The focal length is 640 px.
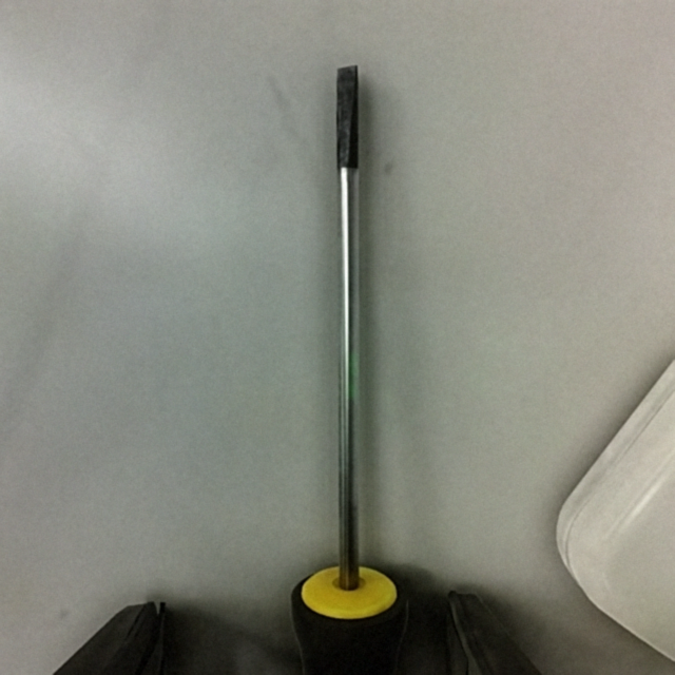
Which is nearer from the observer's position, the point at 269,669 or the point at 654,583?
the point at 654,583

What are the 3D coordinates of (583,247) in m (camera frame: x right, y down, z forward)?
(0.037, -0.014, 0.095)

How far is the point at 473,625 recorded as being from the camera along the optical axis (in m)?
0.091

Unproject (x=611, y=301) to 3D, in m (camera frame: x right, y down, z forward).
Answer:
(0.042, -0.006, 0.097)

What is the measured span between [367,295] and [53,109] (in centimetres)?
5.4

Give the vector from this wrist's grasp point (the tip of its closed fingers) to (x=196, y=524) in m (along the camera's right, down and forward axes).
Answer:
(-0.019, -0.018, 0.001)

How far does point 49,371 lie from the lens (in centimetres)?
10.1

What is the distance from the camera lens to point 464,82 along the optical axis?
92 millimetres

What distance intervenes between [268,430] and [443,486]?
0.098ft

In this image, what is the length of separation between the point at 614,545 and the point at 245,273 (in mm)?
65

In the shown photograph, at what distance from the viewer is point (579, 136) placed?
92 millimetres

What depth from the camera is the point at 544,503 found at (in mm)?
103

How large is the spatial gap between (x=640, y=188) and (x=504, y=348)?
31mm

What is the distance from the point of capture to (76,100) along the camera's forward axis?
0.094 m

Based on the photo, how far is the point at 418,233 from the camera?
0.314ft

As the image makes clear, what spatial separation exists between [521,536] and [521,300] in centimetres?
3.9

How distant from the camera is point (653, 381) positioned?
0.099 m

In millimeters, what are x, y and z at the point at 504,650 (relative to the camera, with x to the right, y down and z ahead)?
(22, 42, 85)

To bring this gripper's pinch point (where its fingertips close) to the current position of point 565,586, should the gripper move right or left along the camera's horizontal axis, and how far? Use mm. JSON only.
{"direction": "right", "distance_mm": 43}

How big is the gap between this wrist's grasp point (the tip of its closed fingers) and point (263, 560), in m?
0.015

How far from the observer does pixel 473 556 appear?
0.105 m

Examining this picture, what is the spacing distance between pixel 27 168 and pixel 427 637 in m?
0.099
